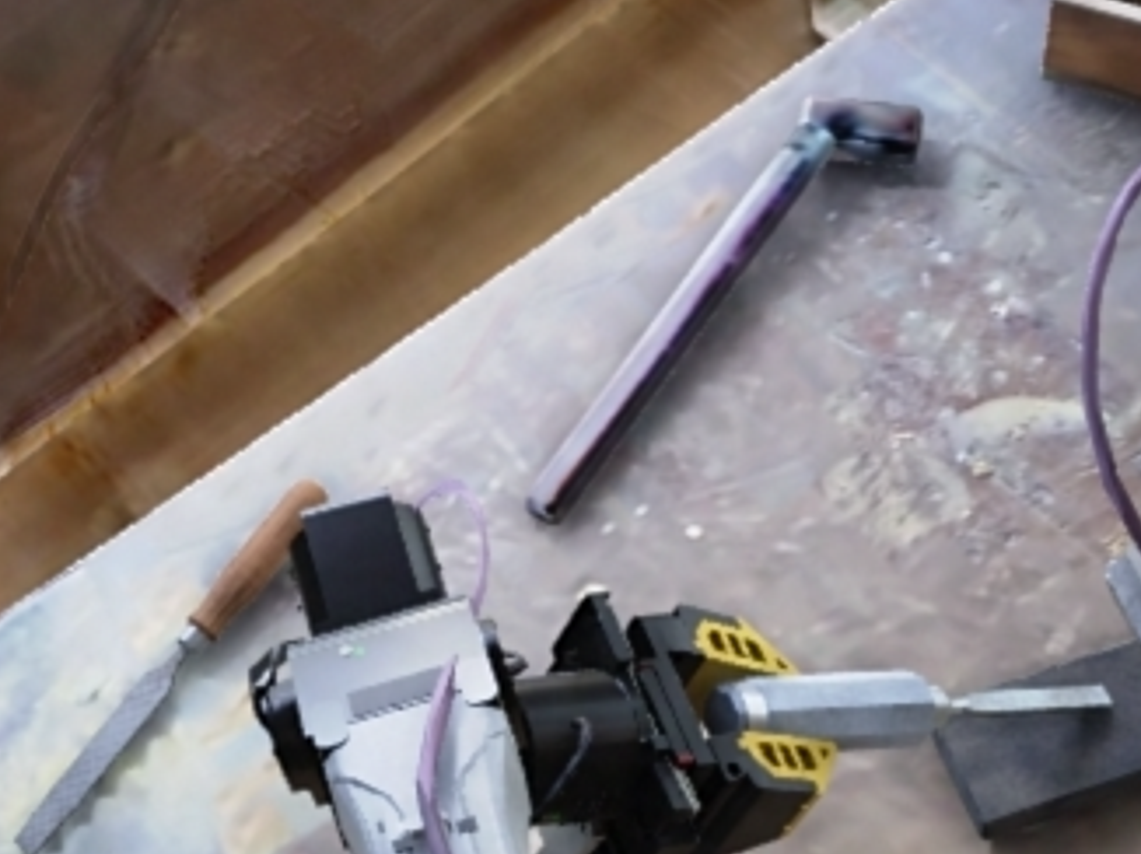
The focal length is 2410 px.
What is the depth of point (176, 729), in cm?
114.7
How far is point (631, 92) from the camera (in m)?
2.180
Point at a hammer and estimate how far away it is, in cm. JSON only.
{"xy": [645, 365], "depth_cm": 119.2}
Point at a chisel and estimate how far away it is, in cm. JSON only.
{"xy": [782, 698], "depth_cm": 95.7}
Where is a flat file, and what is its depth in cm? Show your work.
Location: (159, 680)
Opposite edges: (25, 850), (319, 483)
Apparent size = √((319 - 25)² + (850 - 483)²) = 470 px
Real size ≈ 22.3 cm
Depth = focal length × real size / apparent size = 2410 × 22.3 / 470 = 114.3 cm
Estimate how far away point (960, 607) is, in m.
1.107
